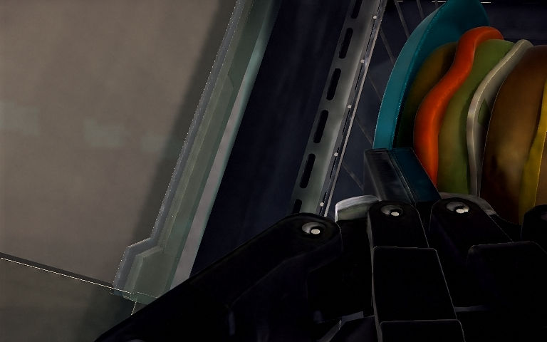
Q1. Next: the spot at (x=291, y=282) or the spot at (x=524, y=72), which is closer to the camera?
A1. The spot at (x=291, y=282).

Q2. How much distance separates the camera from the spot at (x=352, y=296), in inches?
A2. 4.9 inches.

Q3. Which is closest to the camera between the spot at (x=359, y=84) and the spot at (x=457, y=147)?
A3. The spot at (x=457, y=147).

